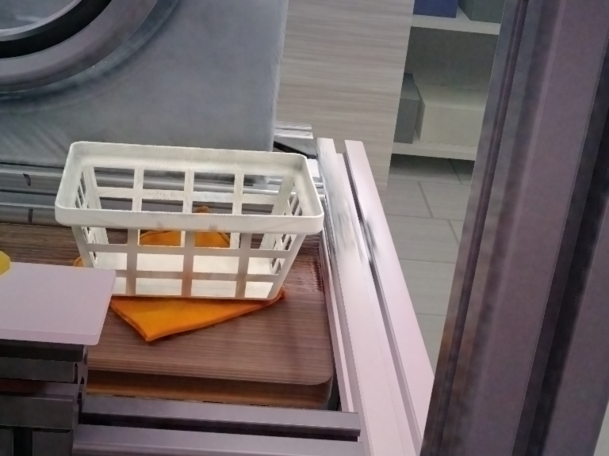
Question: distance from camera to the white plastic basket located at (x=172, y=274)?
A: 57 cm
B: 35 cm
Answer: A: 57 cm

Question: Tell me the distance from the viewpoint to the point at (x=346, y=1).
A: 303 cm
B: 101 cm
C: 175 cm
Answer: B: 101 cm

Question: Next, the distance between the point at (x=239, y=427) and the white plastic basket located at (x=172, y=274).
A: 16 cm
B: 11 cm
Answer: A: 16 cm

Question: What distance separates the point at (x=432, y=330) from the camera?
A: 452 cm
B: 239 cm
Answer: B: 239 cm

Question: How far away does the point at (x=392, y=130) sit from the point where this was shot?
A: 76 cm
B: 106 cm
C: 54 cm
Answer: B: 106 cm

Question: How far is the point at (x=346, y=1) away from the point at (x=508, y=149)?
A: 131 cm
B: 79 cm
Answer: B: 79 cm

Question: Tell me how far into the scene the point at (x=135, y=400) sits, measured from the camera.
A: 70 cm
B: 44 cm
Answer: B: 44 cm

